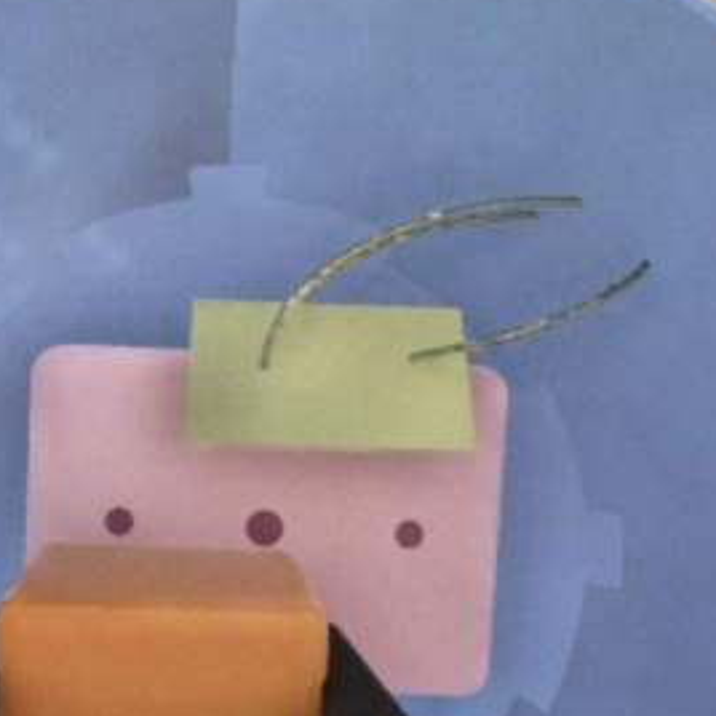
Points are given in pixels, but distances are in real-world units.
- need distance the spot at pixel (594, 196) to the spot at pixel (439, 126)
- It's about 2.1 cm.
- Checking: how far is the spot at pixel (594, 196) from my camera right now?
- Somewhere near 13.8 cm.
- What distance is the spot at pixel (541, 271) from the camera at?
- Looks like 15.2 cm.
- Tell me the distance from the viewpoint to the spot at pixel (495, 86).
- Approximately 13.0 cm.
- Any idea how far the spot at pixel (468, 142) is from the spot at pixel (495, 86)?
- Just about 1.2 cm.
- Range to the spot at pixel (439, 126)?
- The depth is 14.0 cm.
- What's the camera's distance to the spot at pixel (180, 484)?
- Around 13.8 cm.
- distance from camera to the spot at pixel (468, 142)?
- 14.1 cm or so.
